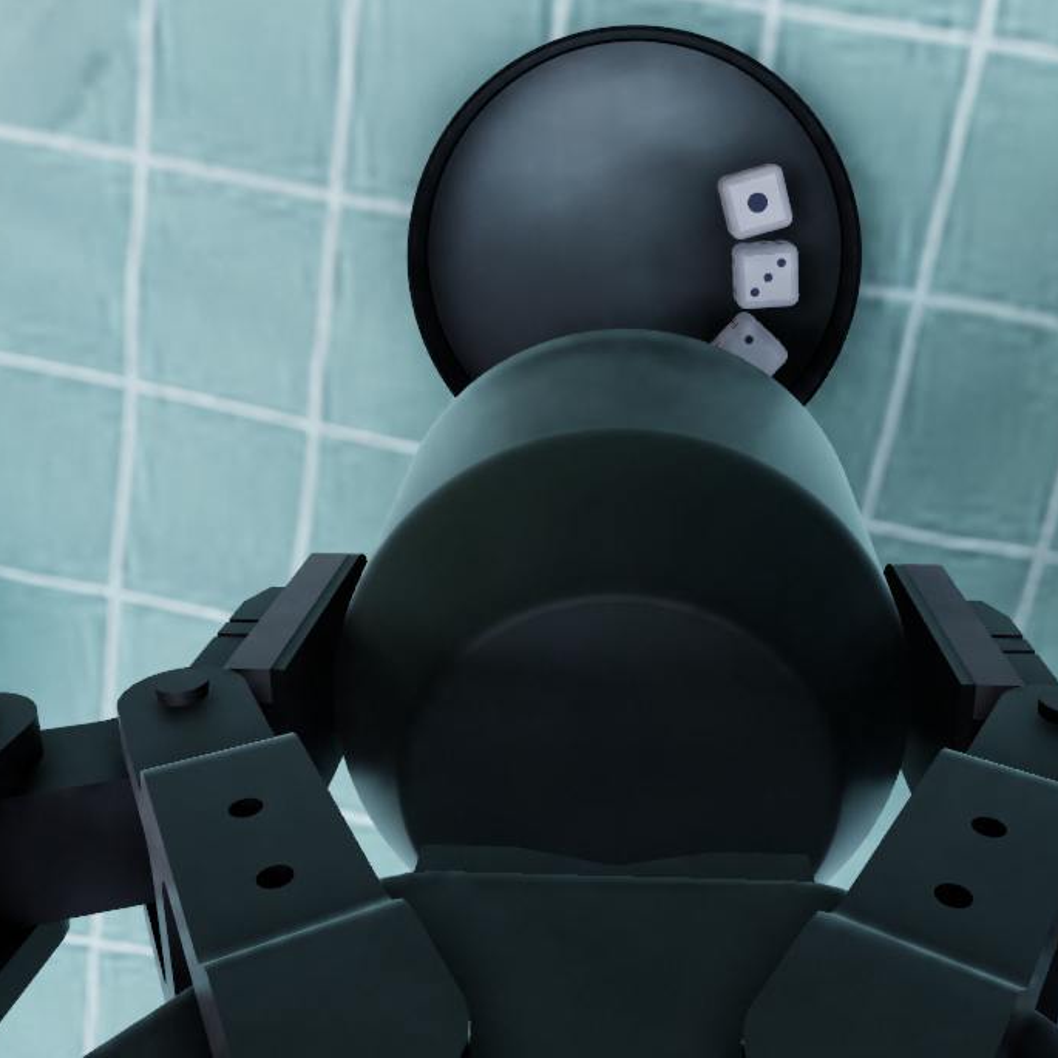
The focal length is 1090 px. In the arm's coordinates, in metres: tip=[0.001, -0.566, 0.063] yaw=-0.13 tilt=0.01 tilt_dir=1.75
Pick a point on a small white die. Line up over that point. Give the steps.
Small white die: at (773, 277)
Where the gripper would land: (628, 464)
Gap right in the picture ≈ 0.026 m
Gap up in the picture ≈ 0.041 m
Picture right, in the arm's axes = (cos(yaw), sin(yaw)) = (cos(-0.13), sin(-0.13)) = (0.992, -0.130)
Picture up, in the arm's axes = (-sin(yaw), cos(yaw)) = (0.130, 0.992)
Move = gap right · picture right + gap up · picture up = 0.026 · (0.992, -0.130) + 0.041 · (0.130, 0.992) = (0.031, 0.037) m
New position = tip + move = (0.001, -0.566) + (0.031, 0.037) = (0.032, -0.529) m
Distance to move = √(0.031² + 0.037²) = 0.048 m
Already lined up (within 0.02 m)? 0.048 ≥ 0.02, so no
